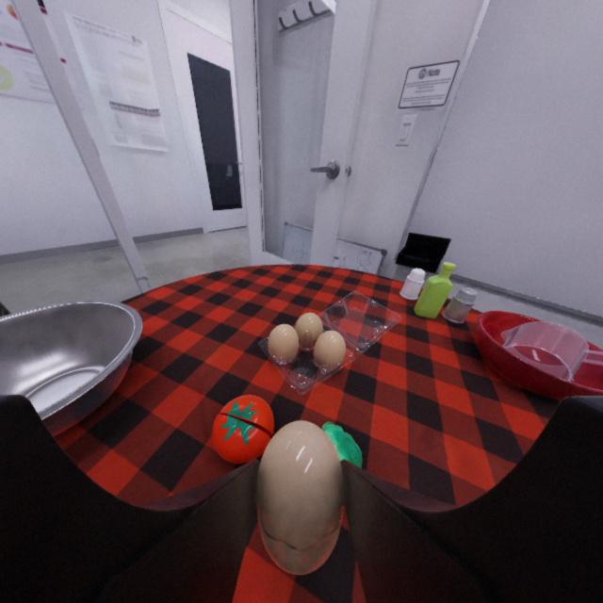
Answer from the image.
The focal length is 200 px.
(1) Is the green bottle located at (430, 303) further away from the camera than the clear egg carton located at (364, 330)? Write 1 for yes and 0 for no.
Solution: 1
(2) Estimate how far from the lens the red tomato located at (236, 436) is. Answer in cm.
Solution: 18.0 cm.
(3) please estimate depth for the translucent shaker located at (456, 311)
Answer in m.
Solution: 0.409 m.
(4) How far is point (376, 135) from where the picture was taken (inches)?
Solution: 41.9 in.
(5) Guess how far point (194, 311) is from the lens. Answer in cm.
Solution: 39.1 cm.
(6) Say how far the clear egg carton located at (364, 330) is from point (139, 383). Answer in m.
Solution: 0.343 m.
